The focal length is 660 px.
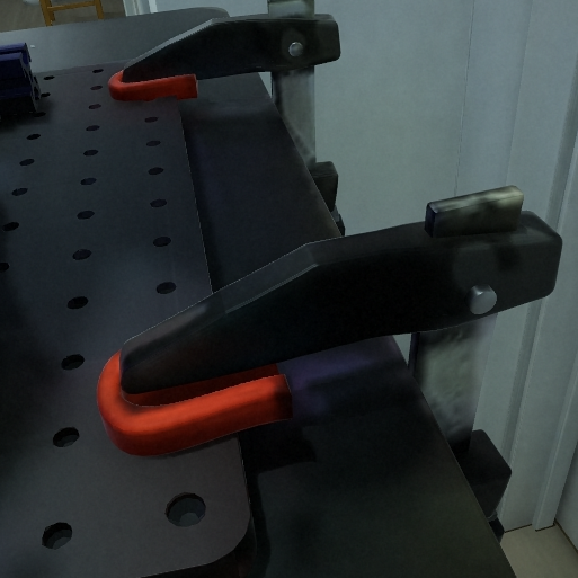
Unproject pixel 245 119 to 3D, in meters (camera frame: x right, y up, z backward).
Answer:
(-0.021, 0.080, -0.315)

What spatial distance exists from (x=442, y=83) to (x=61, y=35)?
20.21 inches

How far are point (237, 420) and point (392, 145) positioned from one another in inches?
29.84

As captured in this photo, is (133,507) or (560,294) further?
(560,294)

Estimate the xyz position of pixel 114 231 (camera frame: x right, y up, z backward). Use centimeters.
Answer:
(-5.7, 1.9, -21.6)

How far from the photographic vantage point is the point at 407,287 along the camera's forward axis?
14.8cm

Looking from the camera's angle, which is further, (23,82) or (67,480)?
(23,82)

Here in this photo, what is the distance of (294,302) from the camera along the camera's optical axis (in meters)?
0.14

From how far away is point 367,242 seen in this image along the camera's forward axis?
0.474 ft

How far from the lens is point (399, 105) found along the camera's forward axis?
0.83 m

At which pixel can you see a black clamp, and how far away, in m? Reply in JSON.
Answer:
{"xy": [238, 51], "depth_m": 0.311}

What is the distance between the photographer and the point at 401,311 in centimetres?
15.2

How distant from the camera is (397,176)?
2.895ft

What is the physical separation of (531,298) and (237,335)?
0.07 m

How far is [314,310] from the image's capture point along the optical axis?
145mm

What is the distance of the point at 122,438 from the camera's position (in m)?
0.14

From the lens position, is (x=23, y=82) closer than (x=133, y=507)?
No

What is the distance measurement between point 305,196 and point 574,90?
47.0 cm
